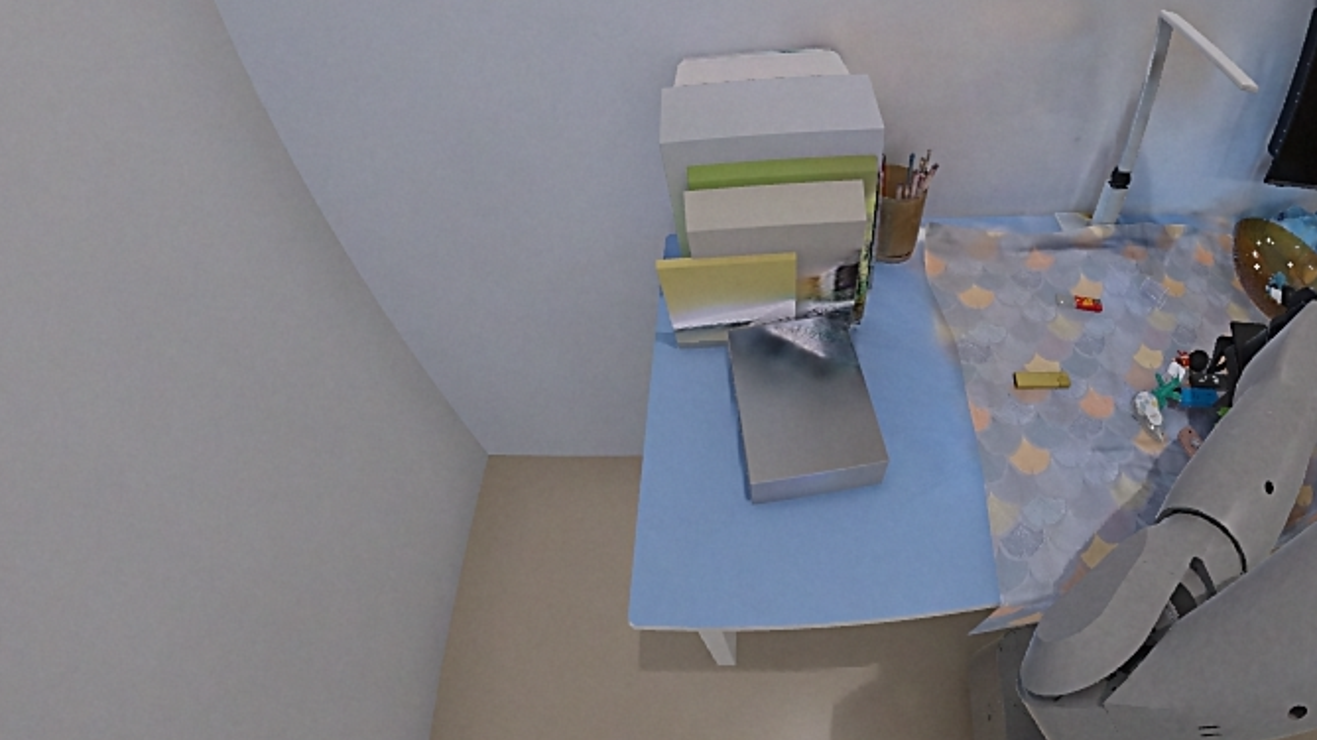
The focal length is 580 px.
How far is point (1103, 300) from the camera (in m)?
0.72
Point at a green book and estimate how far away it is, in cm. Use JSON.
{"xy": [774, 168], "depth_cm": 57.8}
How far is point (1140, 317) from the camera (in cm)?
68.4
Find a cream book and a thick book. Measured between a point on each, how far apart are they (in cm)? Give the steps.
Cream book: pixel (737, 231), depth ≈ 59.8 cm
Thick book: pixel (817, 384), depth ≈ 64.6 cm
Gap across the image ≈ 19.4 cm
Depth gap = 64.6 - 59.8 = 4.8 cm
Distance = √(gap across the image² + depth gap²) = √(19.4² + 4.8²) = 20.0 cm
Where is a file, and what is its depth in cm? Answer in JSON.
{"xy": [754, 61], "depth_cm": 65.0}
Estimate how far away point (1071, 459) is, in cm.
56.9
